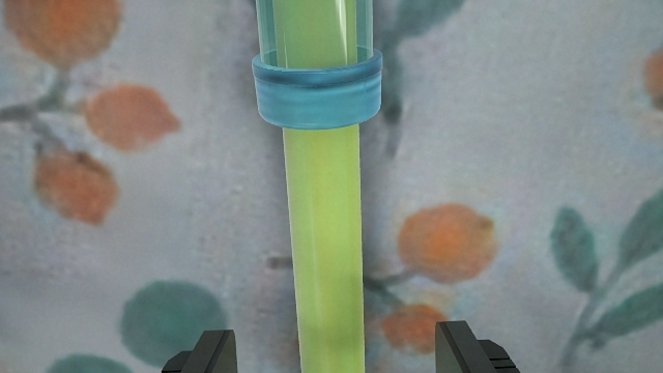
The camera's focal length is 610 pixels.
Could you tell me how far apart pixel 430,66 and the blue green toy water gun located at 320,104 really are? No need to be exact. Answer: ~4 cm
How do pixel 345,277 and the blue green toy water gun located at 320,104 compare, which is closer to the camera? Answer: the blue green toy water gun located at 320,104
What is the depth value of pixel 169,103? No need to be exact. Answer: ~17 cm
distance camera pixel 144,166
No need to be exact. Answer: ~17 cm
closest to cam between pixel 430,66 and pixel 540,315? Answer: pixel 430,66
